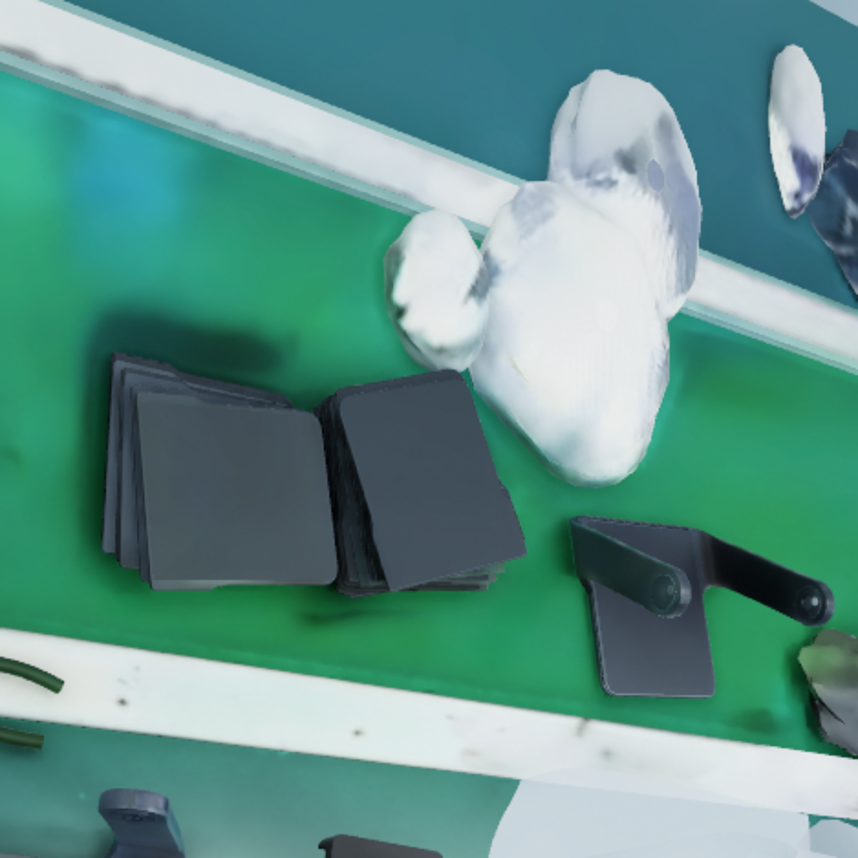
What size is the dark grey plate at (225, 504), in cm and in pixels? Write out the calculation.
True size ≈ 12.6 cm
Edges: (230, 406), (244, 585)
Apparent size = sqrt((244 - 230)^2 + (585 - 406)^2) = 180 px
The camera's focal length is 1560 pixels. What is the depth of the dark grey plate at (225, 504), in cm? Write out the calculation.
Depth = focal length * true size / apparent size = 1560 * 12.6 / 180 = 109.2 cm
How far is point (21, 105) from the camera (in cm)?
110.7
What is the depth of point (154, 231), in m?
1.139
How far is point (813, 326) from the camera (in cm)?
157.0
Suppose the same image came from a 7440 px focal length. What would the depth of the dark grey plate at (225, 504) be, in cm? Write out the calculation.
Depth = focal length * true size / apparent size = 7440 * 12.6 / 180 = 520.8 cm
